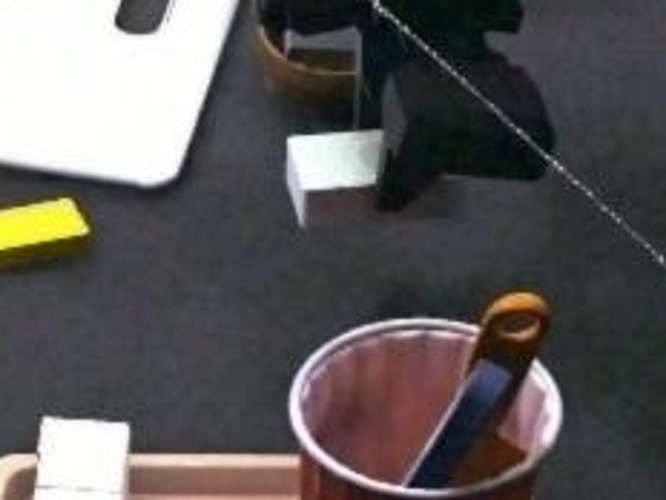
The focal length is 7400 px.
what is distance of the surface at (130, 139) to the camera
[m]
approx. 3.11 metres
Give an estimate of the distance between the surface at (592, 308) and the surface at (311, 110). [m]
approx. 0.17 metres
What depth would a depth sensor at the camera report for the surface at (406, 403) in m?
approx. 2.85 metres
how far is the surface at (76, 24) from the surface at (130, 139) in real life
[m]
approx. 0.08 metres
I need the actual distance from the surface at (523, 464) to the surface at (406, 403), not the on-screen one. [m]
approx. 0.09 metres
What's the range from the camera to the surface at (87, 274) in m?
approx. 3.04 metres
